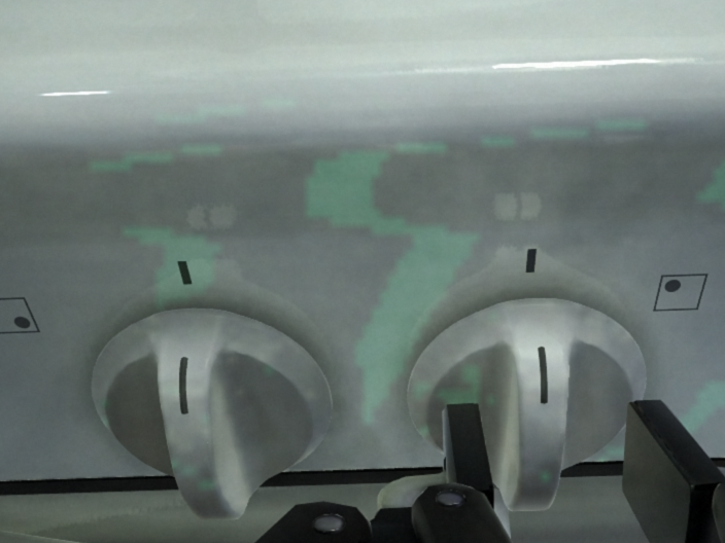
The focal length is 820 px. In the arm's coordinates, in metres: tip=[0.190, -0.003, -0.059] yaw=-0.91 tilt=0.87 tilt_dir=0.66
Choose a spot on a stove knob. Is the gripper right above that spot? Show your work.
Stove knob: pixel (221, 375)
Where the gripper would land: (530, 500)
Error right in the picture ≈ -0.069 m
Error up in the picture ≈ 0.016 m
Picture right, in the arm's axes = (cos(yaw), sin(yaw)) = (cos(-0.91), sin(-0.91)) = (0.614, -0.790)
Picture up, in the arm's axes = (-sin(yaw), cos(yaw)) = (0.790, 0.614)
Move = error right · picture right + error up · picture up = -0.069 · (0.614, -0.790) + 0.016 · (0.790, 0.614) = (-0.030, 0.064) m
Target = tip + move = (0.190, -0.003) + (-0.030, 0.064) = (0.160, 0.061) m
Distance to move = √((-0.030)² + 0.064²) = 0.071 m
Lined up (within 0.02 m)? 0.071 ≥ 0.02, so no
